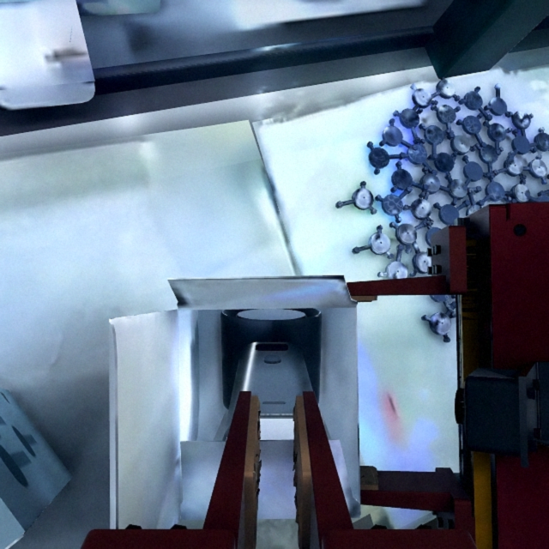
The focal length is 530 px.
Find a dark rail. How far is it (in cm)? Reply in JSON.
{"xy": [170, 74], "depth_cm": 41.3}
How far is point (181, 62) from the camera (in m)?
0.412
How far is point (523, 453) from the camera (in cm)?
16.0
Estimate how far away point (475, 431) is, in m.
0.168
